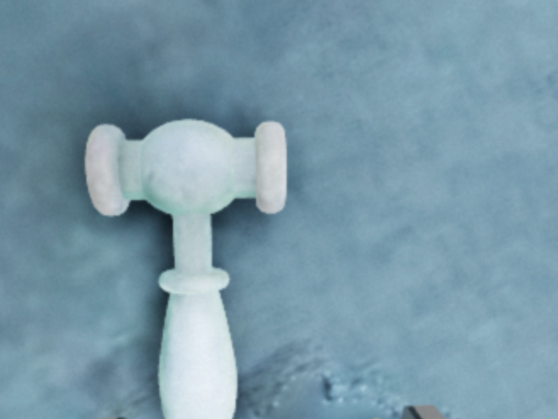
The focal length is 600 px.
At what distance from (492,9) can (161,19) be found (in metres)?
0.130

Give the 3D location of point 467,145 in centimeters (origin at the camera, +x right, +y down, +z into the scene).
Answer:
(7.6, -2.5, 25.5)

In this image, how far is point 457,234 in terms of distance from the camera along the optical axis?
256 mm

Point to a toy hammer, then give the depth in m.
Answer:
(204, 177), 0.219 m

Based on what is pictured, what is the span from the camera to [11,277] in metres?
0.251

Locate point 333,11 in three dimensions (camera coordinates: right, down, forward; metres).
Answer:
(0.021, -0.077, 0.251)

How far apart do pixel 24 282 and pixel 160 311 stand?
0.194 ft

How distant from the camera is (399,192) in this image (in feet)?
0.835

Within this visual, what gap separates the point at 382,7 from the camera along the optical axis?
0.826ft

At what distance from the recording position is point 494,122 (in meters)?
0.255

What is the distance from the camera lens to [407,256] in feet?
0.838

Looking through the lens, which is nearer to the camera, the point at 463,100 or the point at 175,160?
the point at 175,160

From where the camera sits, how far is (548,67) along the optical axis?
25.5cm

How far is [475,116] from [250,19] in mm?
98

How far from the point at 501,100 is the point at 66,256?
0.622ft

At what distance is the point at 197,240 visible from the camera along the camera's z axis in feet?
0.754
